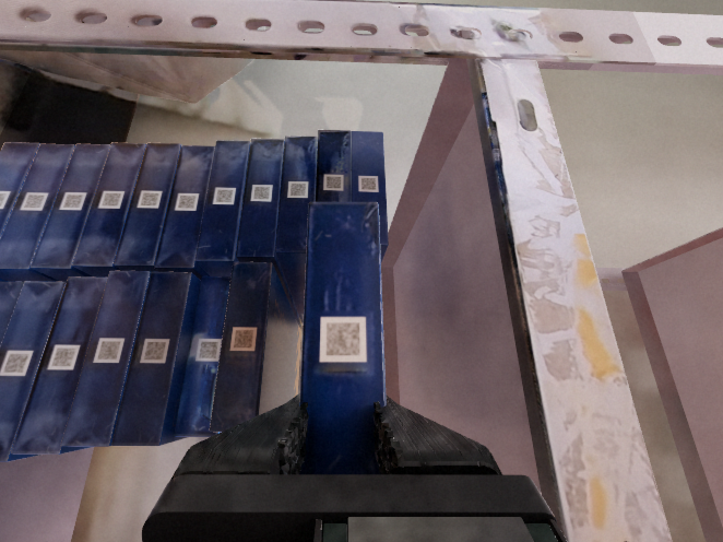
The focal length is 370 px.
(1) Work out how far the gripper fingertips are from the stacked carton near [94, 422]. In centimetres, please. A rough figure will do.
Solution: Distance is 15 cm.
